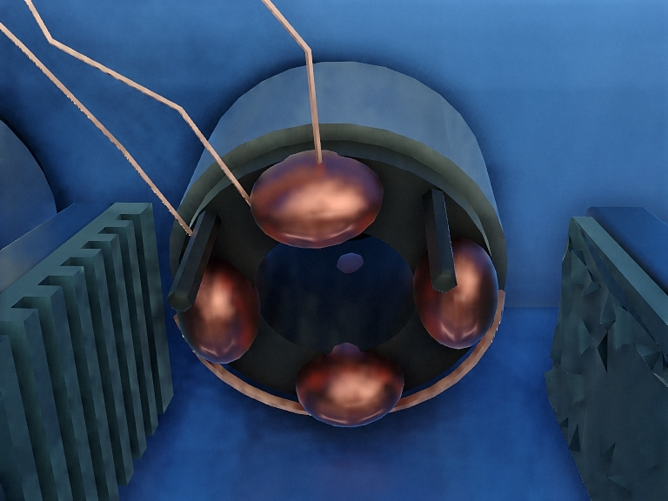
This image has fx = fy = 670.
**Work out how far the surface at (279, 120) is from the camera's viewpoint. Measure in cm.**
6.4 cm

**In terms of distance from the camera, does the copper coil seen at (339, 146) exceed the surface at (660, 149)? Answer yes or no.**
no

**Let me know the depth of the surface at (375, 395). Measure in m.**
0.071 m

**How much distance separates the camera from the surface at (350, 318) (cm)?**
7.8 cm

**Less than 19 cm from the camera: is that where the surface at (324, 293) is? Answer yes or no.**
yes

